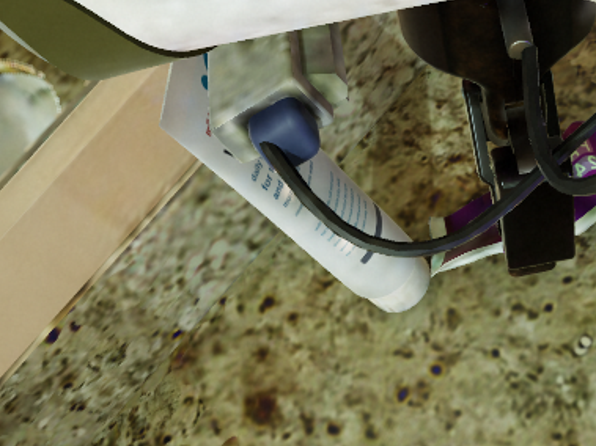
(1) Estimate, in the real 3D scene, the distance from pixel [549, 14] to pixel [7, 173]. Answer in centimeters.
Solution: 27cm
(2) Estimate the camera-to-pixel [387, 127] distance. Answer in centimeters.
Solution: 58cm
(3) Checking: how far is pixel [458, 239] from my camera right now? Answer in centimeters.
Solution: 30cm
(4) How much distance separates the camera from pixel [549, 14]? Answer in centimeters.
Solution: 34cm
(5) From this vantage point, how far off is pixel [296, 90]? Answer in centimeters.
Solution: 30cm
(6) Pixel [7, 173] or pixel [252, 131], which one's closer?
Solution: pixel [252, 131]
